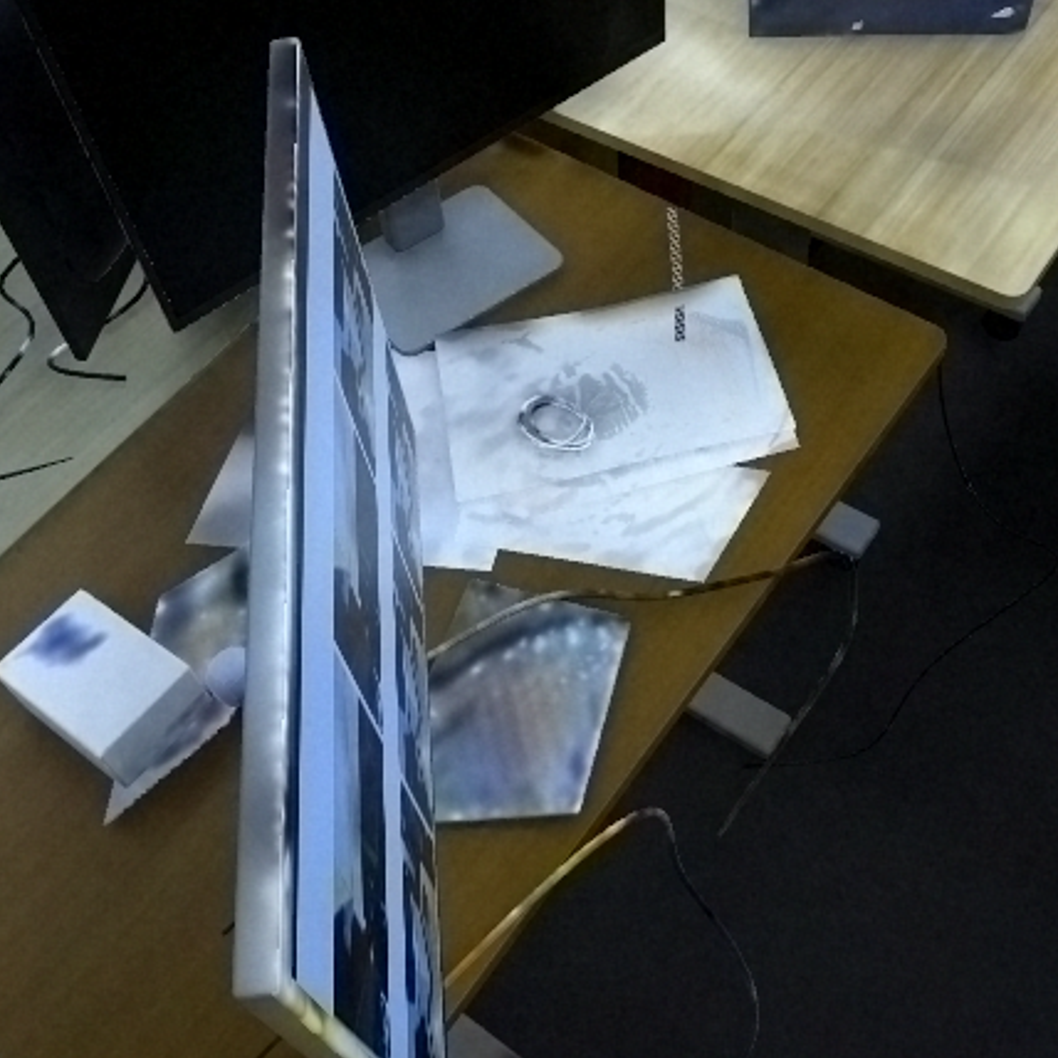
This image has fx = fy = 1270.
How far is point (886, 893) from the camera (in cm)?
168.7
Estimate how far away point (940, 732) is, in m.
1.81
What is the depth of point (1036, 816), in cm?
172.8
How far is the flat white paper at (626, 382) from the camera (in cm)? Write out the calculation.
Actual size ≈ 32.4 cm
Edge pixels: (445, 418), (768, 355)
Apparent size = √((768 − 445)² + (418 − 355)²) = 329 px
Distance from the camera = focal length × actual size / apparent size = 1270 × 32.4 / 329 = 125.1 cm
